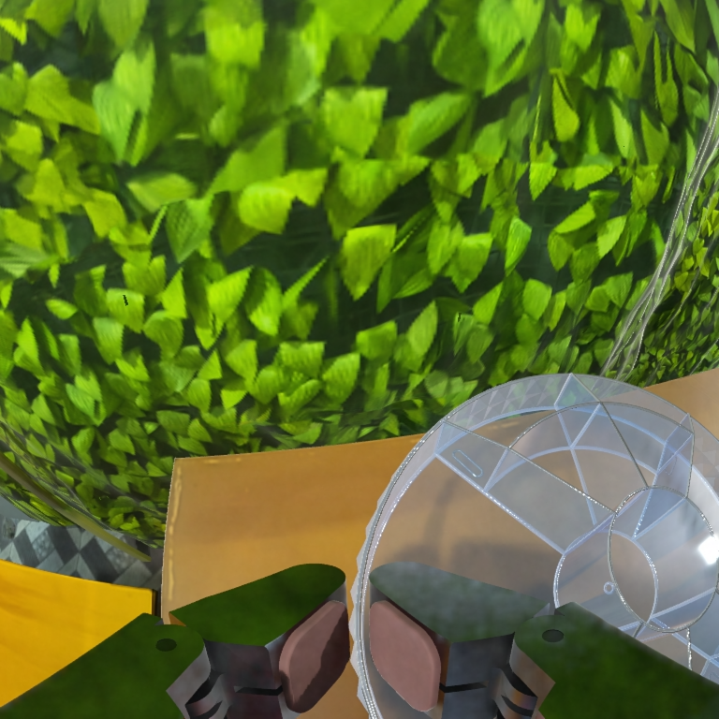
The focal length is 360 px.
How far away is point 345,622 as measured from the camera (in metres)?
0.086

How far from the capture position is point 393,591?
0.086 meters

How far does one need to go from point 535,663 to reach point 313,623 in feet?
0.174

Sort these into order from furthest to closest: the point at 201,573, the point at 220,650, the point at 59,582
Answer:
the point at 59,582 > the point at 201,573 > the point at 220,650

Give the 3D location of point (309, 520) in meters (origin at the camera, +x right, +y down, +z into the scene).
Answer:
(-0.032, 0.103, 0.215)

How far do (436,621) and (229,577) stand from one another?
166 mm

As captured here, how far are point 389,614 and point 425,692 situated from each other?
24mm

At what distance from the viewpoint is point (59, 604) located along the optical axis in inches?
8.17

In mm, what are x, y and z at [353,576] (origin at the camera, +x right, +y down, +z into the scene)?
(-4, 129, 189)

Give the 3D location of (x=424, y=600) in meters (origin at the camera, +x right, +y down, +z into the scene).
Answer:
(0.017, 0.064, 0.080)

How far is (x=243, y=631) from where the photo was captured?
6.4 cm

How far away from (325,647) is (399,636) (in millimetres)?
20

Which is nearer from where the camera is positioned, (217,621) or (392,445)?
(217,621)

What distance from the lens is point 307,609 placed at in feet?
0.251

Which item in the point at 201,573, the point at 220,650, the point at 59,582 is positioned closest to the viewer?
the point at 220,650

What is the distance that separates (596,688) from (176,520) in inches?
9.64

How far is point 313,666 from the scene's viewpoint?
0.069m

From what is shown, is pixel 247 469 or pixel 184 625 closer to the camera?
pixel 184 625

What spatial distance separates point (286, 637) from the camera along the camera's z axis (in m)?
0.066

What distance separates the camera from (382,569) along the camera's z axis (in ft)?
0.328

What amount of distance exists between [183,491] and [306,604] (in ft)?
0.603

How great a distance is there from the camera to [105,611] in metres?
0.217

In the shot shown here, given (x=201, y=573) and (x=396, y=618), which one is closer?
(x=396, y=618)
